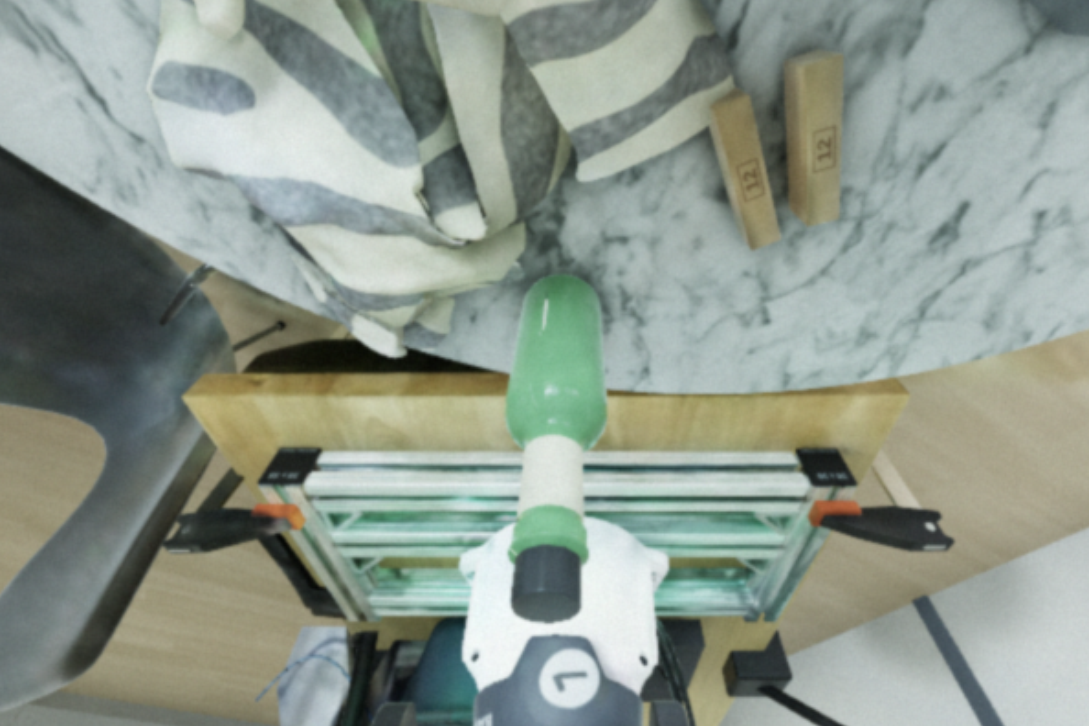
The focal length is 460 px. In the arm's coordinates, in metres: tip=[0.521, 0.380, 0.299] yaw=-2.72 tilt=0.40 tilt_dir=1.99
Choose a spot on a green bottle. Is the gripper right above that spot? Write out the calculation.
Green bottle: at (552, 365)
Spot straight below the gripper: (560, 270)
Error right in the image ≈ -0.001 m
Error up in the image ≈ -0.001 m
Image right, in the arm's axes = (cos(yaw), sin(yaw)) = (cos(-2.72), sin(-2.72)) = (-0.912, -0.409)
Image up, in the arm's axes = (-sin(yaw), cos(yaw)) = (0.409, -0.912)
Move = error right * image right + error up * image up = -0.001 * (-0.912, -0.409) + (-0.001) * (0.409, -0.912) = (0.001, 0.001) m
Goal = tip + move = (0.521, 0.380) + (0.001, 0.001) = (0.522, 0.381) m
Length of the move = sqrt(0.001^2 + 0.001^2) = 0.001 m
Lined up (within 0.02 m)? 0.001 < 0.02, so yes
